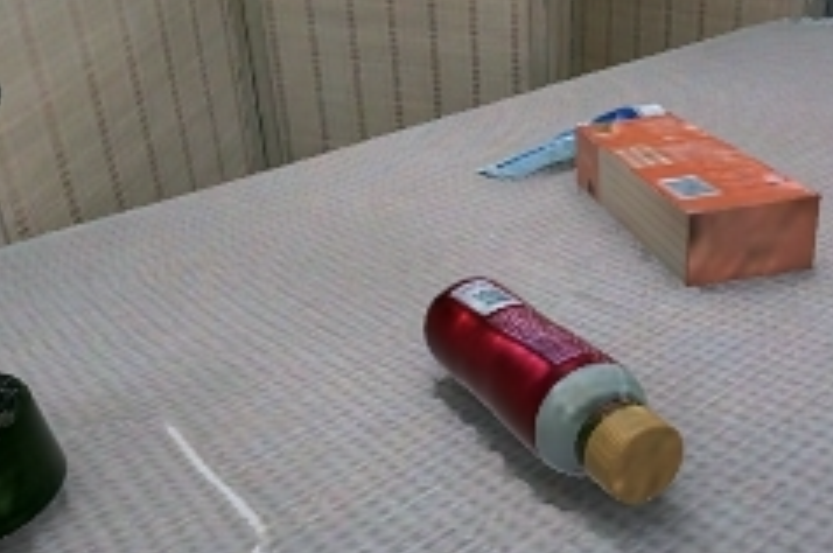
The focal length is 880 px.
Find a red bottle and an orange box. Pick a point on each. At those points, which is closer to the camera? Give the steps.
Red bottle: pixel (533, 404), depth ≈ 39.7 cm
Orange box: pixel (750, 222), depth ≈ 55.7 cm
Compare the depths: 39.7 < 55.7
Closer: red bottle
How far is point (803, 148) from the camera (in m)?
0.79
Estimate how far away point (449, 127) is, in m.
1.01
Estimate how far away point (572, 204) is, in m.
0.74
